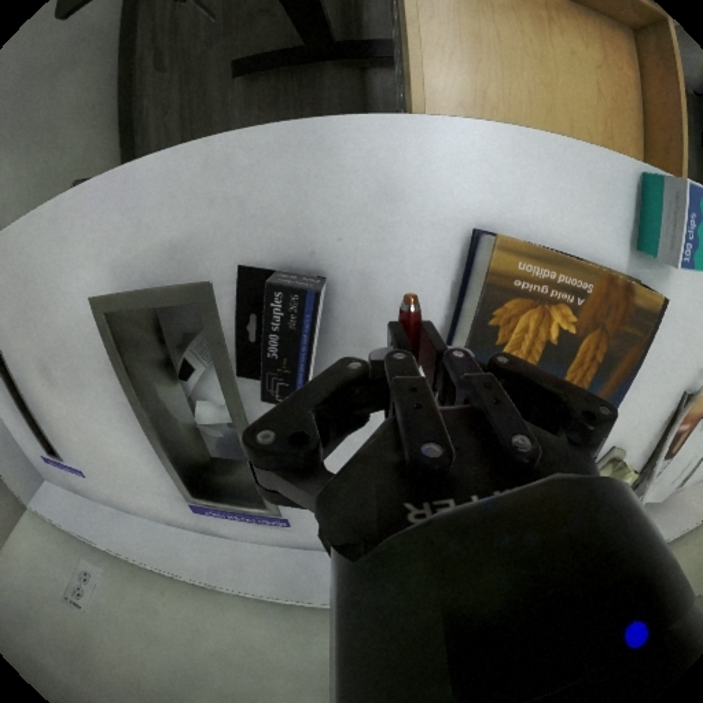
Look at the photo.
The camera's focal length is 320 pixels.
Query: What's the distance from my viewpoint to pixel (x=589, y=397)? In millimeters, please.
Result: Roughly 93 millimeters.
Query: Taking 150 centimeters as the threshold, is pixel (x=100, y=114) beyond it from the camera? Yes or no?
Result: No.
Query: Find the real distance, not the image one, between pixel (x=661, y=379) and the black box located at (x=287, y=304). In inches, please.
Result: Straight line: 17.3 inches.
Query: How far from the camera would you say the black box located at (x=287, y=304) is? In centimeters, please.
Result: The depth is 21.9 centimeters.
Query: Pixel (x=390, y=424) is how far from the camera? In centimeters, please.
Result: 9.3 centimeters.
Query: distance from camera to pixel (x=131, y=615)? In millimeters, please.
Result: Approximately 328 millimeters.
